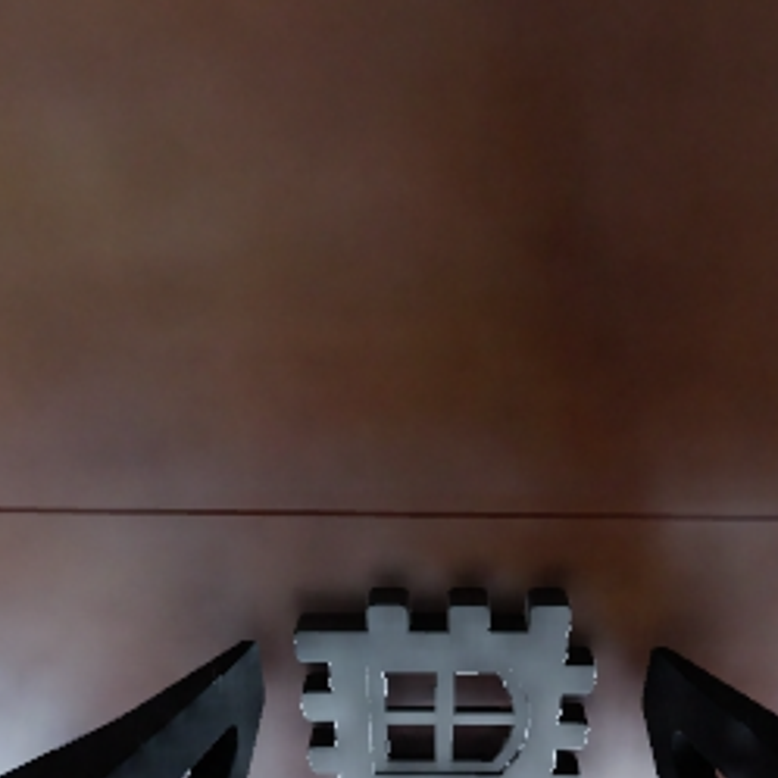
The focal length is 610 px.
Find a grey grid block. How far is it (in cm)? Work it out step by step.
Location: (445, 638)
Edge pixels: (303, 703), (580, 703)
Size in pixels = 580 - 303 = 277 px
Real size ≈ 5.3 cm
Distance from the camera = focal length * real size / size in pixels = 610 * 5.3 / 277 = 11.7 cm
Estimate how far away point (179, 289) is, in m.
0.087
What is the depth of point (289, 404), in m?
0.095
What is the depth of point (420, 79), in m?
0.077
